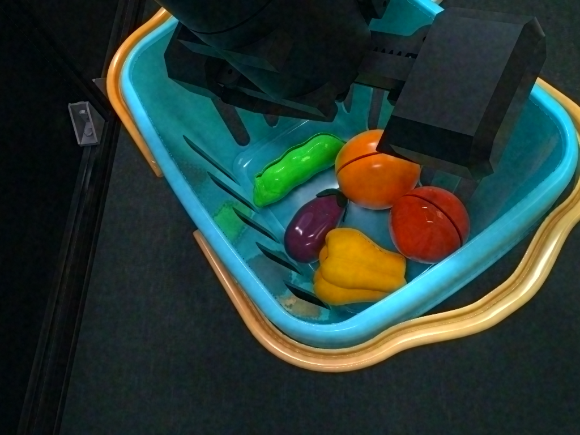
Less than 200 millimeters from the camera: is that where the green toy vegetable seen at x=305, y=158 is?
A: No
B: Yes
A
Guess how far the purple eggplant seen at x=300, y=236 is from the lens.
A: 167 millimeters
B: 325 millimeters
B
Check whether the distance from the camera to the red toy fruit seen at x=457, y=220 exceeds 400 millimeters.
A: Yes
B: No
B
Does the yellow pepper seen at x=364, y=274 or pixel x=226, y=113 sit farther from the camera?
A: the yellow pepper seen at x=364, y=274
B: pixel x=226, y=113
B
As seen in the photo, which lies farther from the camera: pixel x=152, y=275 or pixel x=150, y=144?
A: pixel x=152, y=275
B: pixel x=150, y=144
A
